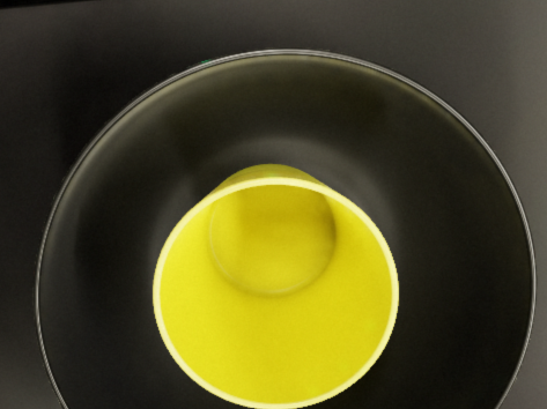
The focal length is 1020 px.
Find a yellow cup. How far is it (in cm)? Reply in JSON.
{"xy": [293, 310], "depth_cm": 39.7}
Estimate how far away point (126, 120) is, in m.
0.340
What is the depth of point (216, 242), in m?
0.404
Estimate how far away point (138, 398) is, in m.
0.406
